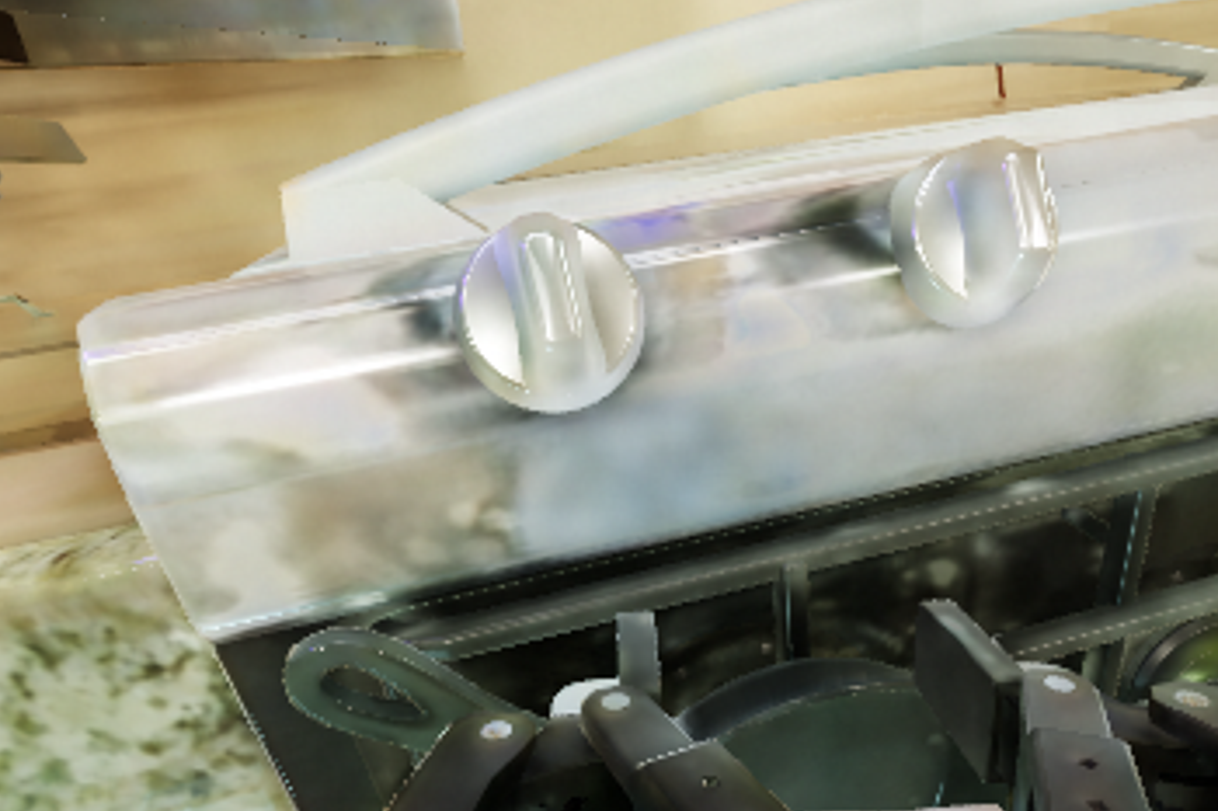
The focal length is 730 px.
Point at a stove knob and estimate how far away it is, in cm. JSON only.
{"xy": [523, 339], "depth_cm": 18.0}
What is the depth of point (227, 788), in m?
0.239
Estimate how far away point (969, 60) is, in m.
0.535
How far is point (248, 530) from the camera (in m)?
0.192
